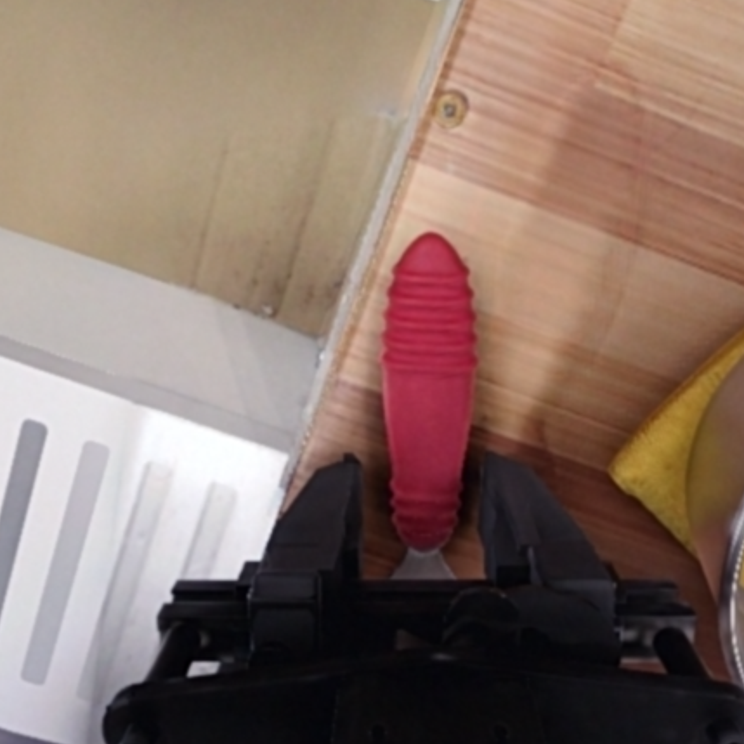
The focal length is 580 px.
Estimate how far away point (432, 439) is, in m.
0.141
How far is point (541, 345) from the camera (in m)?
0.152
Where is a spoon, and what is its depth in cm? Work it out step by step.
Position in the image: (437, 410)
Edge pixels: (385, 404), (471, 404)
Size in pixels = 471 − 385 = 86 px
Actual size ≈ 2.1 cm
Distance from the camera = focal length × actual size ÷ size in pixels = 580 × 2.1 ÷ 86 = 14.2 cm
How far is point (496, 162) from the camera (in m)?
0.142
